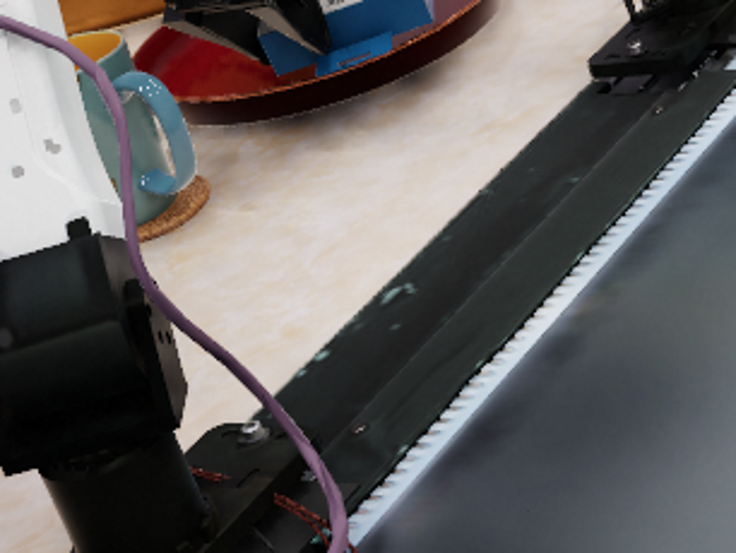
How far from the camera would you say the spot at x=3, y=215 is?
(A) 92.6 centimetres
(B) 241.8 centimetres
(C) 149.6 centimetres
(A)
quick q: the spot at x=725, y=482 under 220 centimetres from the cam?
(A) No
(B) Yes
(B)
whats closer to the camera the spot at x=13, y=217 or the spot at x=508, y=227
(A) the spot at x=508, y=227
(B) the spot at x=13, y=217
(B)
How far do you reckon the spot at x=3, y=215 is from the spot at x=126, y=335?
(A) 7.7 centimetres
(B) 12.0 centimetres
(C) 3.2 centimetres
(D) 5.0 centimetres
(A)
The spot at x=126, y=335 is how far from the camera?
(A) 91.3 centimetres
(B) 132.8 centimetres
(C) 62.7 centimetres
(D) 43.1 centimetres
(A)
